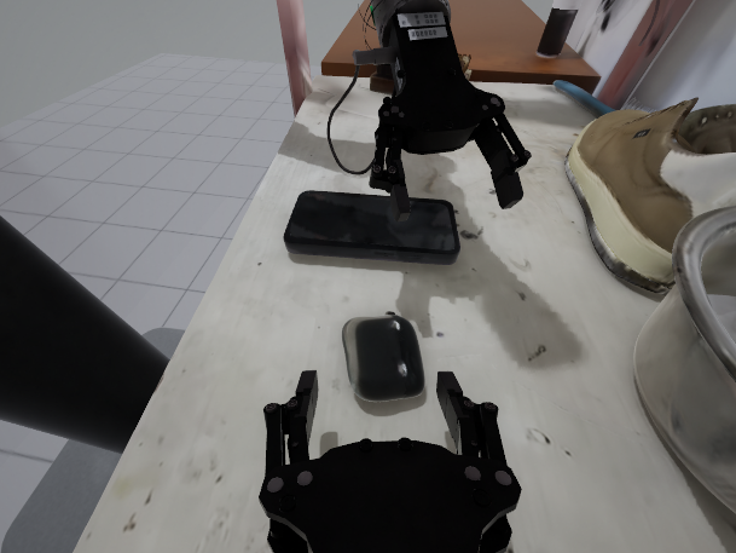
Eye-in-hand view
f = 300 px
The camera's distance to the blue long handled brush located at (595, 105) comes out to 19.5 inches.
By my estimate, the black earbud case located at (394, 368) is 7.7 inches from the camera.
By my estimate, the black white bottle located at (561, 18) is 23.6 inches from the camera.
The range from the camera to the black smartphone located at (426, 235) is 11.0 inches.
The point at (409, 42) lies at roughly 8.5 inches from the camera.
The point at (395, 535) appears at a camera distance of 3.5 inches.
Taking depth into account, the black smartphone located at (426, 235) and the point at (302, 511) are 9.0 inches apart.
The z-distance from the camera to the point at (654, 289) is 10.2 inches.
